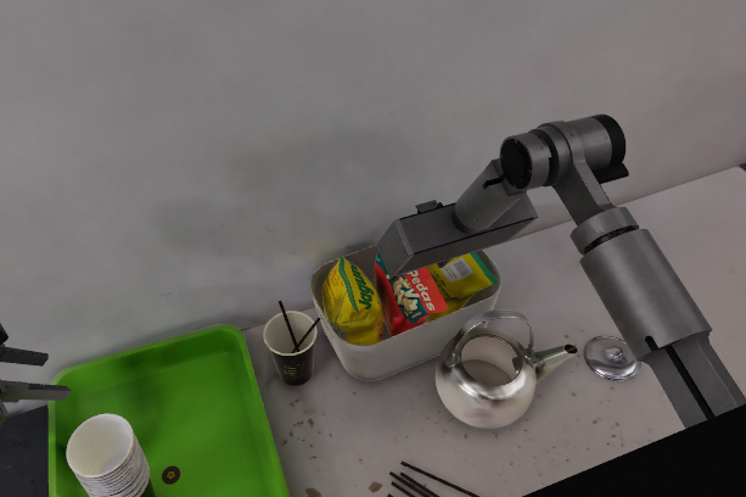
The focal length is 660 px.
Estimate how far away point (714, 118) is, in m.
1.070
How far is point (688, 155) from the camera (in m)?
1.112
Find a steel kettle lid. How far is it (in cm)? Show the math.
Pixel: (609, 355)
Edges: (594, 337), (626, 380)
Span in pixels = sqrt((626 - 594)^2 + (380 - 337)^2) = 54 px
Real span ≈ 7.2 cm
Distance from the camera = focal length * real span / span in pixels = 660 * 7.2 / 54 = 88.0 cm
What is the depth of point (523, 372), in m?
0.828
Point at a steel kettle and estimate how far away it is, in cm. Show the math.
Pixel: (481, 374)
Edges: (458, 332), (532, 396)
Span in pixels = sqrt((532 - 458)^2 + (396 - 332)^2) = 98 px
Real span ≈ 12.7 cm
Distance from the camera = focal length * real span / span in pixels = 660 * 12.7 / 98 = 85.5 cm
